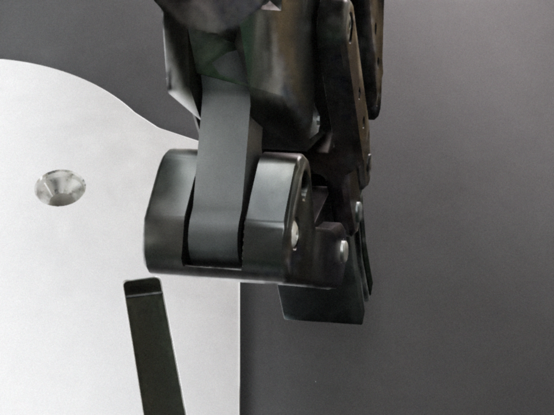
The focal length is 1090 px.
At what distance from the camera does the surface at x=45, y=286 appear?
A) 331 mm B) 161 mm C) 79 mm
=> A)
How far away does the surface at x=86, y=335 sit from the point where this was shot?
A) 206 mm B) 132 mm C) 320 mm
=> C)
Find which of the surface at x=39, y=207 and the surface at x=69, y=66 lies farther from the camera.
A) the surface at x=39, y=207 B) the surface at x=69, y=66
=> B)
